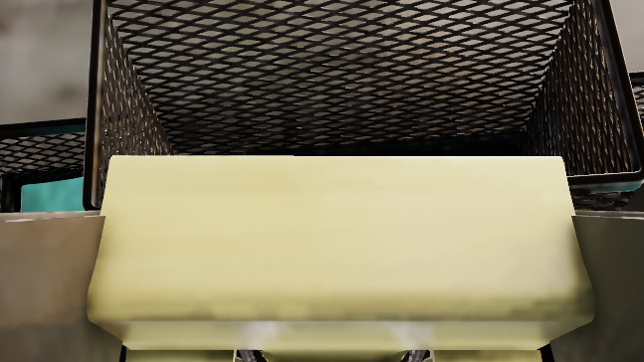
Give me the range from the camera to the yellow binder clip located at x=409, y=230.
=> The depth is 90 millimeters.
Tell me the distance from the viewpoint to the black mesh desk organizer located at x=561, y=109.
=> The black mesh desk organizer located at x=561, y=109 sits about 214 millimeters away.
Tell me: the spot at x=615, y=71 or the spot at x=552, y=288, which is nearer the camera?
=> The spot at x=552, y=288, I think.
